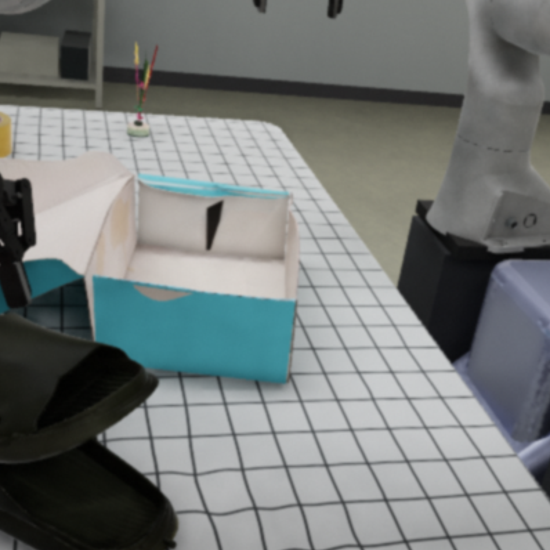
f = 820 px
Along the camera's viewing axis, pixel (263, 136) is 156.1 centimetres out.
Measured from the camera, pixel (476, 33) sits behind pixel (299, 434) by 37.4 centimetres.
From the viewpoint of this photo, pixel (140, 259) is 103.9 centimetres away.
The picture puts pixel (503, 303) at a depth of 107.4 centimetres.
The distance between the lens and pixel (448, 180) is 120.5 centimetres.
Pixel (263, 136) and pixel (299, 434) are 89.7 centimetres apart.
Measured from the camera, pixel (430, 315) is 123.0 centimetres away.
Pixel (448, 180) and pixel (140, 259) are 47.2 centimetres apart.
